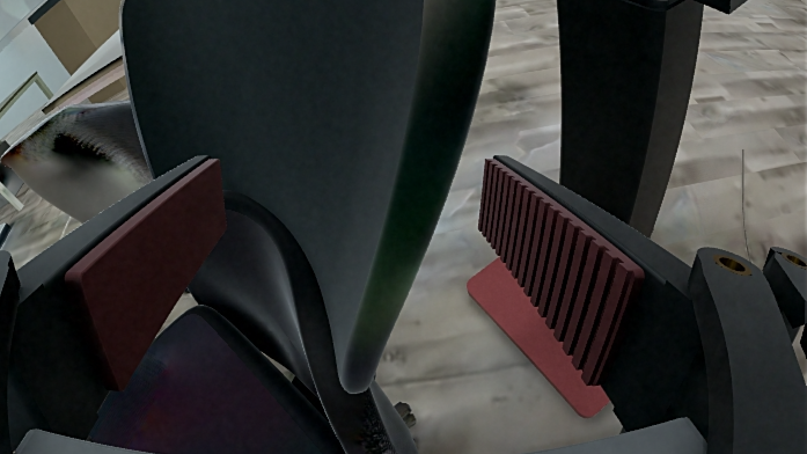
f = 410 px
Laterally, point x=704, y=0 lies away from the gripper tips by 32.7 cm right.
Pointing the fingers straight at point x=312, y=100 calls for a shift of 2.5 cm left and 1.5 cm up.
